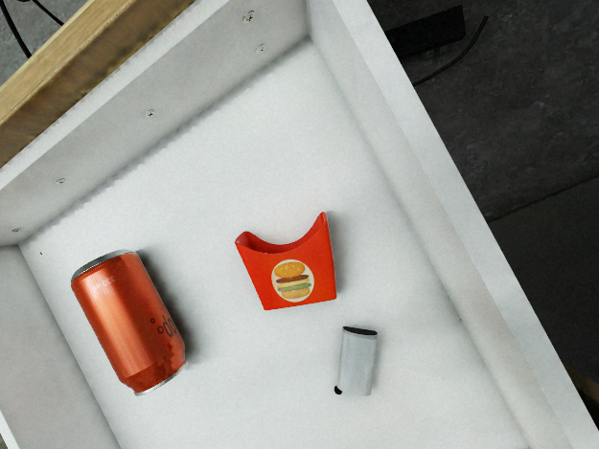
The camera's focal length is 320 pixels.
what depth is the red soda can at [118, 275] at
24.2 cm
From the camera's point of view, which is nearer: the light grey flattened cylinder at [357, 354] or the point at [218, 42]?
the point at [218, 42]
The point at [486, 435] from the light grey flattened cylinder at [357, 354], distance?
11.7 cm
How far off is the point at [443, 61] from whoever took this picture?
96.1 cm
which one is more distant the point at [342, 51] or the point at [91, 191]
the point at [91, 191]
